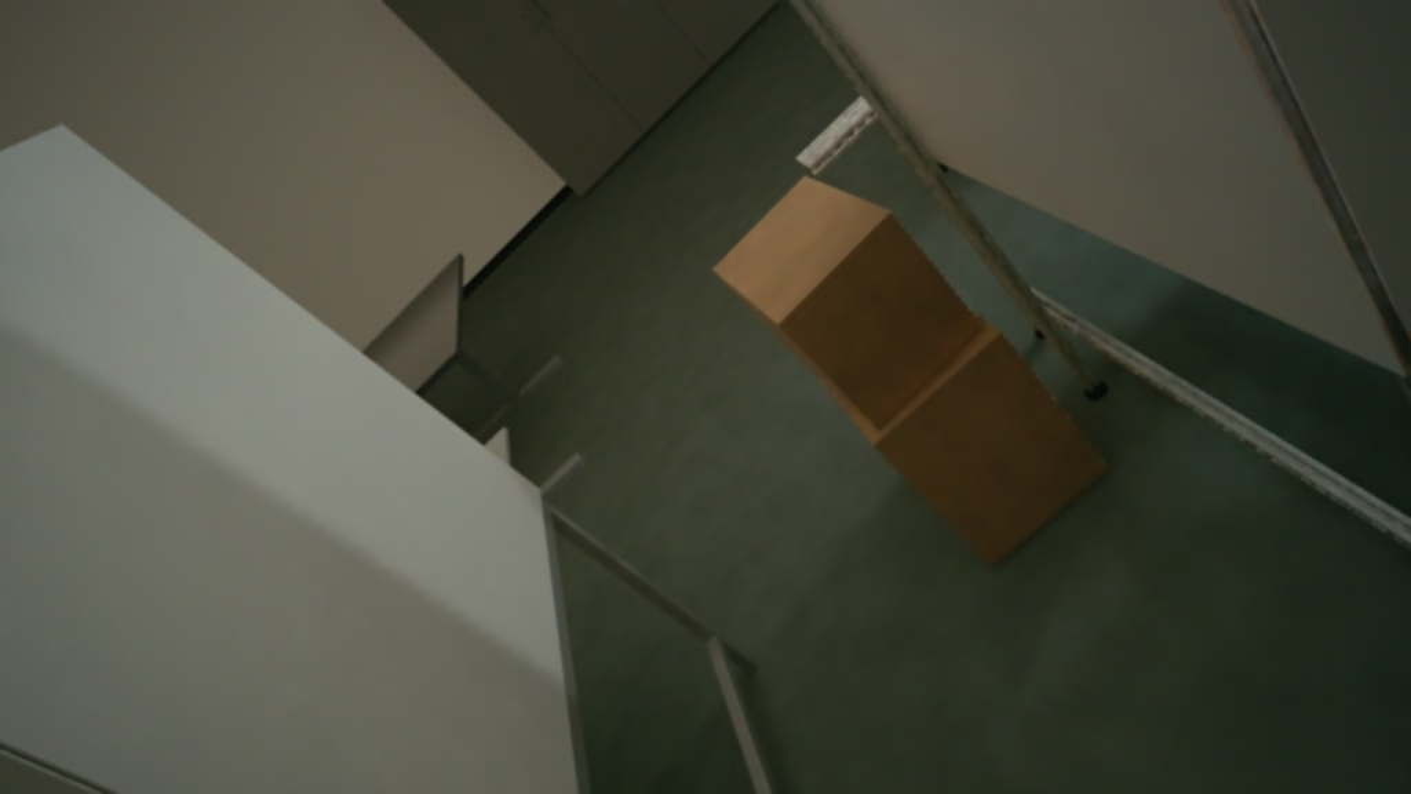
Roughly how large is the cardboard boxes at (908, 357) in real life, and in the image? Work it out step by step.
Physical span ≈ 87.0 cm
Opposite edges: (772, 208), (1053, 516)
Apparent span = √((1053 − 772)² + (516 − 208)²) = 417 px
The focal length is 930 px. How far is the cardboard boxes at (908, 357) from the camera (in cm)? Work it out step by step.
Distance = focal length × physical span / apparent span = 930 × 87.0 / 417 = 194.0 cm
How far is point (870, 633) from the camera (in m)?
2.10
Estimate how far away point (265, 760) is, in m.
0.89
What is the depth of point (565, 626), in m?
1.61
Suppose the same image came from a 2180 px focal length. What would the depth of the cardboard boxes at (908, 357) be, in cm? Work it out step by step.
Distance = focal length × physical span / apparent span = 2180 × 87.0 / 417 = 454.8 cm
